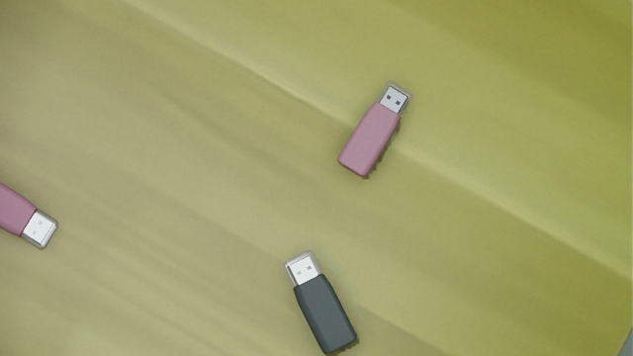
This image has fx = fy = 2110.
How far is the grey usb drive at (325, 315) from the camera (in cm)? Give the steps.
Real span ~ 4.0 cm
Edges: (307, 279), (341, 347)
Span in the image = sqrt((341 - 307)**2 + (347 - 279)**2) = 76 px
Depth = focal length * real span / span in the image = 2110 * 4.0 / 76 = 111.1 cm
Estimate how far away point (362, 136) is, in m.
1.135
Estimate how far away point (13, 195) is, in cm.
113.6
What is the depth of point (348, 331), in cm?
111.8
